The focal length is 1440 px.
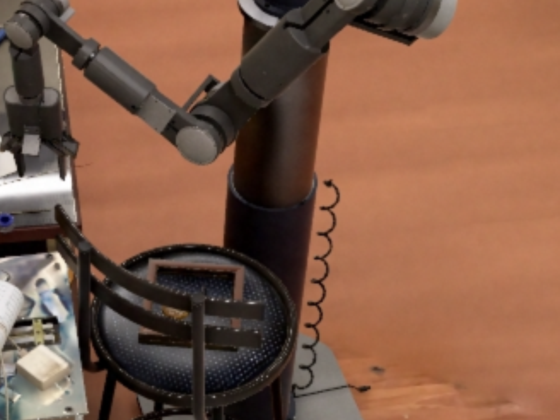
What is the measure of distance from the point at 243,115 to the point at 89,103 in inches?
78.36

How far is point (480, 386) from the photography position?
139.14 inches

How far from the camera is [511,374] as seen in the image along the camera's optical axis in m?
3.568

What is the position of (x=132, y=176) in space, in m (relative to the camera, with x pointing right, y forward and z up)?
(-0.407, 3.964, 0.092)

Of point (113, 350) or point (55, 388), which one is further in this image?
point (113, 350)

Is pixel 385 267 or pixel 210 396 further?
pixel 385 267

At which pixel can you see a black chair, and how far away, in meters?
(253, 369), 2.506 meters

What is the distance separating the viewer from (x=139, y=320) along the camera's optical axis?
2301 mm

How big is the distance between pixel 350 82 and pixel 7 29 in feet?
7.257

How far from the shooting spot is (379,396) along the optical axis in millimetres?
3489

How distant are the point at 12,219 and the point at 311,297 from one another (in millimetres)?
1374

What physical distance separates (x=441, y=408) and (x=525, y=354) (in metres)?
0.288

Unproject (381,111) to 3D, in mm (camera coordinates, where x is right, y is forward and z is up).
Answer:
(296, 4230, 287)

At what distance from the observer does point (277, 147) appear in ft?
8.828

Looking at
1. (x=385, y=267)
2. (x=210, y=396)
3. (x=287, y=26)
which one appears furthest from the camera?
(x=385, y=267)

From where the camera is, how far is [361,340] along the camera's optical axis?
3.609 meters

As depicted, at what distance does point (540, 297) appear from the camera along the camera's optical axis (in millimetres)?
3755

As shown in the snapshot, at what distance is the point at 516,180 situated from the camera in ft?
13.332
